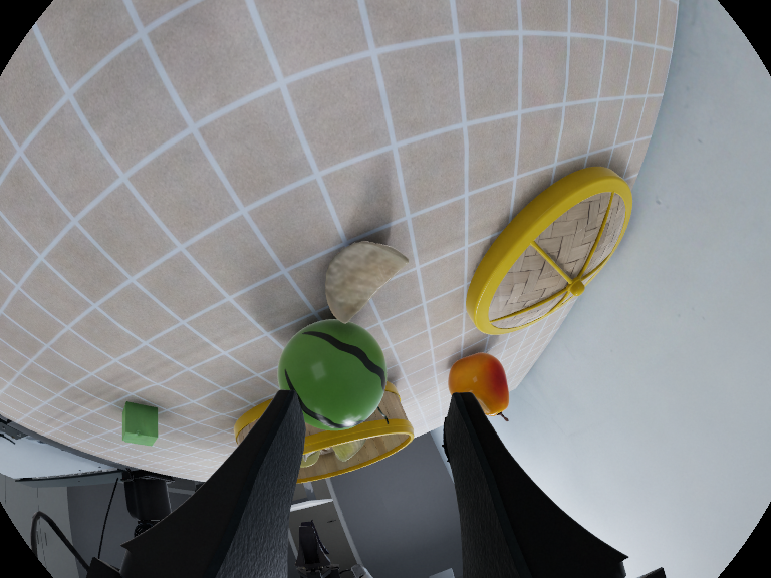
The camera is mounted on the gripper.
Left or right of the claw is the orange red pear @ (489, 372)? Right
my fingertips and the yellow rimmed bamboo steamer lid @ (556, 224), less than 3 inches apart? No
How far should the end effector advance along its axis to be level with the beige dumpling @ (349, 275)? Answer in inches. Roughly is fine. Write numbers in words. Three inches
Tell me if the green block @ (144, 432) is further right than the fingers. No
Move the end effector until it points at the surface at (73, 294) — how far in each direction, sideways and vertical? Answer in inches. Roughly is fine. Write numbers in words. Seven inches to the left, then one inch up
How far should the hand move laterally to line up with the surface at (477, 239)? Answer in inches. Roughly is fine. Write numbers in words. Three inches to the right
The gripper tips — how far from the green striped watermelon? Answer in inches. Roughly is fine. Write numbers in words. Three inches
